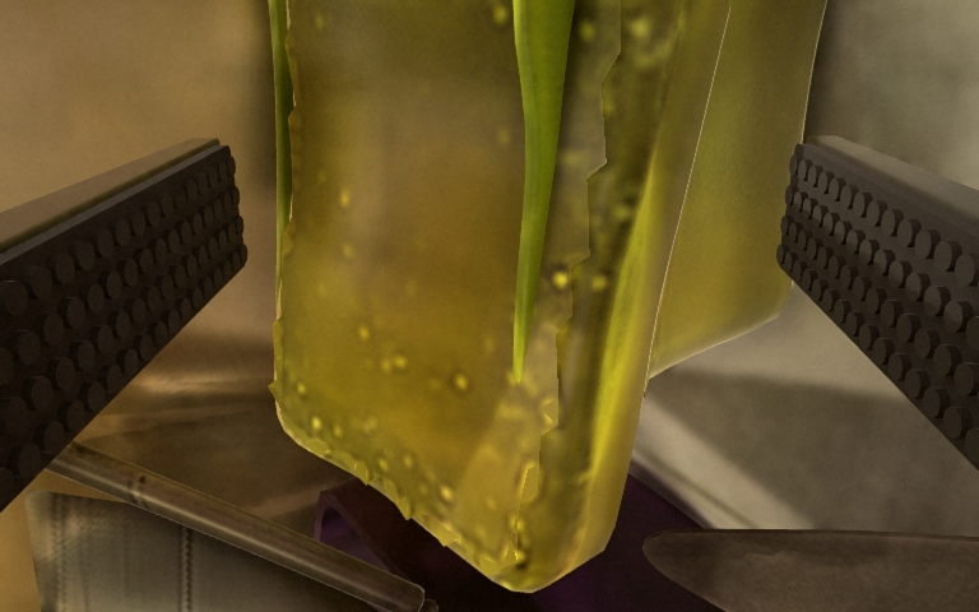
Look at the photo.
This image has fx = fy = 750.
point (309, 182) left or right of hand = left
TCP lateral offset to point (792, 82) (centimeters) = 6.3 right
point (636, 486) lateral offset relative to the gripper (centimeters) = 4.3 right
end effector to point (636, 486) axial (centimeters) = 7.7
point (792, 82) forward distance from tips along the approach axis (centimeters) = 4.5
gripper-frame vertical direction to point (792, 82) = up
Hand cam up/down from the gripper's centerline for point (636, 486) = down
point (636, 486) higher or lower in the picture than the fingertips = lower
